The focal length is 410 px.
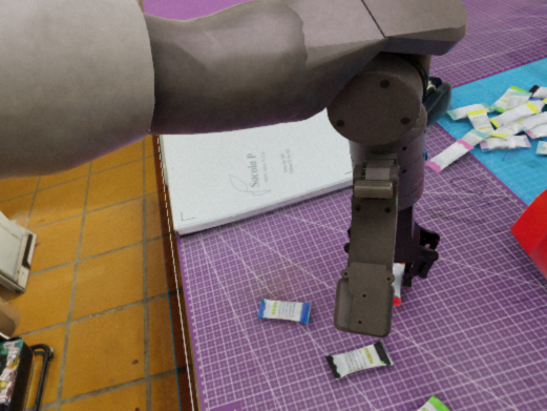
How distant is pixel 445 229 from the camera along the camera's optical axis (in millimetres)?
546

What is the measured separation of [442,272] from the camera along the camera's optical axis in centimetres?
50.2

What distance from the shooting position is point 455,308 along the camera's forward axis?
1.536 ft

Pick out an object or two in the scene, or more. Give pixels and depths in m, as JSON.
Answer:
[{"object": "wrapped sweet", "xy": [537, 131], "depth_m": 0.631}, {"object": "red plastic scraper", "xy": [537, 229], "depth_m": 0.465}]

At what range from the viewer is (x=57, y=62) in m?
0.15

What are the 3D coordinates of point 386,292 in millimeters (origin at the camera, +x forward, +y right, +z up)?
(310, 82, -64)

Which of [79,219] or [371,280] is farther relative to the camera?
[79,219]

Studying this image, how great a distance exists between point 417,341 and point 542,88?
1.565ft

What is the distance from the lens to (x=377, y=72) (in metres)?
0.26

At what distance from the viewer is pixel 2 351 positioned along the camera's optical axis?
131.0 cm

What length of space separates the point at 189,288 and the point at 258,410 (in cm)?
19.0

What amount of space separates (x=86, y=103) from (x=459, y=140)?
23.00 inches

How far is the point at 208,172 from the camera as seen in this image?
682 mm

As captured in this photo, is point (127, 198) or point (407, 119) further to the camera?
point (127, 198)

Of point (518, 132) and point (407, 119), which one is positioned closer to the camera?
point (407, 119)

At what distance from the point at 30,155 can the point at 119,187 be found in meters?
2.01

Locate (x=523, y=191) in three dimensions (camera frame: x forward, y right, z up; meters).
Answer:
(0.569, 0.315, 0.016)

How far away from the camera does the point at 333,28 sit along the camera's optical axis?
22.6 centimetres
